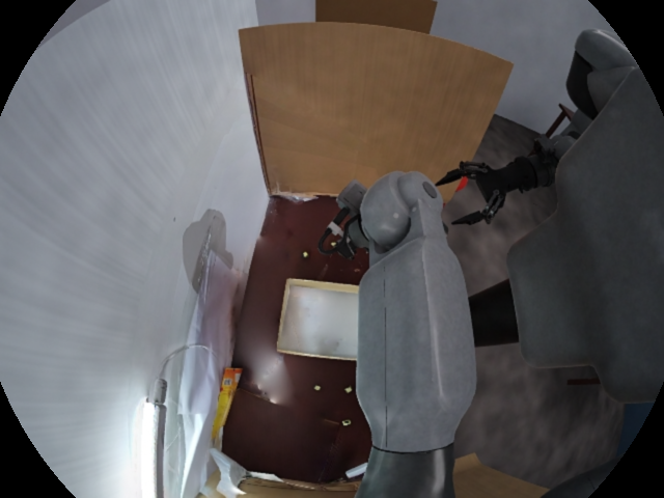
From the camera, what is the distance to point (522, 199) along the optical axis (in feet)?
5.428

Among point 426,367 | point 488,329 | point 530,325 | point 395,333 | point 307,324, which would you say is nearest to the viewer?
point 426,367

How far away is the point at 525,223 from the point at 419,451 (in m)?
2.106

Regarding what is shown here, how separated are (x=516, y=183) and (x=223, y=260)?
1.893 feet

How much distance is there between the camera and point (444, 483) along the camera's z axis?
0.105 m

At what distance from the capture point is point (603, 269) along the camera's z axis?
135mm

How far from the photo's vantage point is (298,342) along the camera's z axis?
530 millimetres

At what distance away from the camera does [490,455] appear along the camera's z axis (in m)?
0.912

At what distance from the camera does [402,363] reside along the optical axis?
6.39 inches

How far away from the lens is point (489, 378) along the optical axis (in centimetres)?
112.6

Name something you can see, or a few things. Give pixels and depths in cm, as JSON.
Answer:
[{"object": "yellow package", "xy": [227, 395], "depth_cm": 43.4}, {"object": "translucent sheet", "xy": [194, 383], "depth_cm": 32.1}, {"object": "wall sheeting panel", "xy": [216, 301], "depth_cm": 41.4}]

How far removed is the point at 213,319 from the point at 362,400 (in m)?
0.326

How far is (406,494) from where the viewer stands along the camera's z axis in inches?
4.03

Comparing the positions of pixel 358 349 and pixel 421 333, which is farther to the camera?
pixel 358 349

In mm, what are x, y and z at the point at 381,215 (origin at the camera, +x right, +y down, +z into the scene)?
(52, -35, 253)

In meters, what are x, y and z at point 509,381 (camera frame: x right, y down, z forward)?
(1.120, 0.833, 1.107)

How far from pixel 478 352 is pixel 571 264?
130.5cm

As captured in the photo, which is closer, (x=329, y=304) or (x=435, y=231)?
(x=435, y=231)
